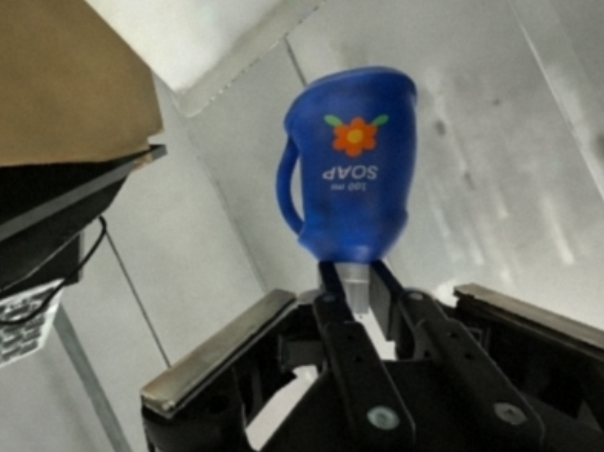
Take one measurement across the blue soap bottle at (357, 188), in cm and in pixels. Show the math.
True size ~ 7.0 cm
Edges: (276, 178), (408, 195)
Apparent size = sqrt((408 - 276)**2 + (195 - 178)**2) = 133 px
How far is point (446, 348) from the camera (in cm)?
8.8
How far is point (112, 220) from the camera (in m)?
0.825
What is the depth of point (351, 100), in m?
0.167
